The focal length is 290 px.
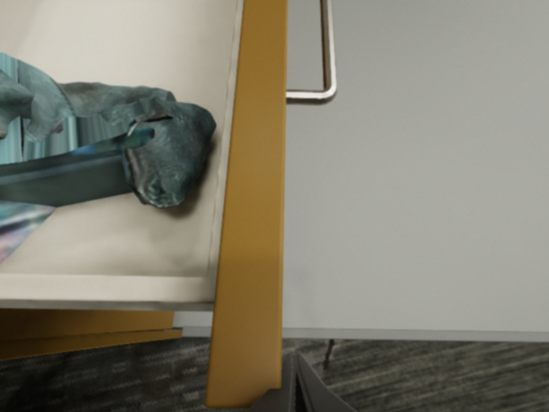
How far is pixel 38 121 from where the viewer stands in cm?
19.1

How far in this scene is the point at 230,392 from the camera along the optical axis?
7.3 centimetres

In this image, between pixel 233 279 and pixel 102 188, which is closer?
pixel 233 279

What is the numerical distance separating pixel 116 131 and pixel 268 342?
0.17 meters

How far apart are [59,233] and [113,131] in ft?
0.32

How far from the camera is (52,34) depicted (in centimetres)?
29.8

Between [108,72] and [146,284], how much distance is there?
25.3 centimetres

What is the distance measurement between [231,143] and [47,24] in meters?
0.33

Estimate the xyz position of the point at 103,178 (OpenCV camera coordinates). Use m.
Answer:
(-0.119, -0.019, 0.208)

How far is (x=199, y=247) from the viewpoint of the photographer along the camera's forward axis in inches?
8.60

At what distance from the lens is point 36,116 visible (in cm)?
19.1

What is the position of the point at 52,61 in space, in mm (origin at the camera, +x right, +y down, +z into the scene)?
(-209, -136, 285)

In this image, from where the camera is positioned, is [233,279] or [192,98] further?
[192,98]

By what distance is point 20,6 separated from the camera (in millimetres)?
313

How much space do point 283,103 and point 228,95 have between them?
0.05 meters

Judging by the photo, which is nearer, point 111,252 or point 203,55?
point 111,252

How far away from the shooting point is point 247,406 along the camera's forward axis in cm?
7.2

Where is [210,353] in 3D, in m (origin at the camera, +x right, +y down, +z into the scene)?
(-0.017, 0.038, 0.077)

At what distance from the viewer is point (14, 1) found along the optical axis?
12.42 inches

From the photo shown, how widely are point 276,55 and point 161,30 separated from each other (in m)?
0.25

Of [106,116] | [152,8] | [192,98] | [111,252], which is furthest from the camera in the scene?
[152,8]

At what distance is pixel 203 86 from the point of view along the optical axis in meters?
0.27

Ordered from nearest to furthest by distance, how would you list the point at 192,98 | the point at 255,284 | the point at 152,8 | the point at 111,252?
the point at 255,284 < the point at 111,252 < the point at 192,98 < the point at 152,8
